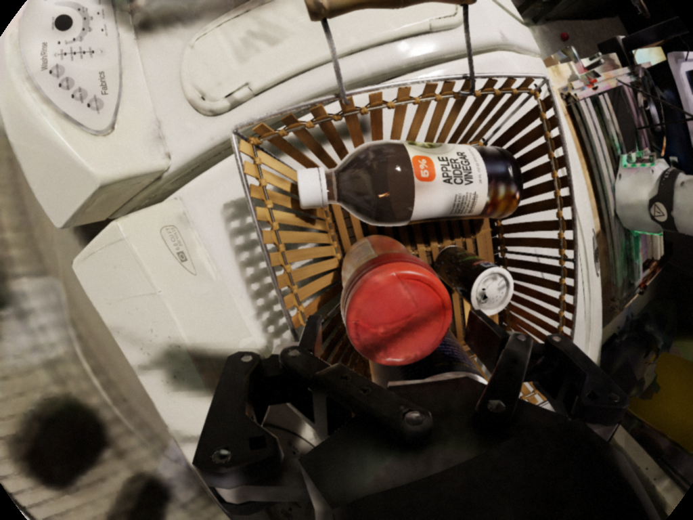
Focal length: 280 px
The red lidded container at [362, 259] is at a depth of 202 millimeters.
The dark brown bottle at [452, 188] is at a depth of 197 millimeters.
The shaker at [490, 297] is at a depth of 202 millimeters.
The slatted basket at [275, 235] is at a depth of 195 millimeters.
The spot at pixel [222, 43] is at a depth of 219 millimeters.
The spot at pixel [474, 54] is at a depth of 248 millimeters.
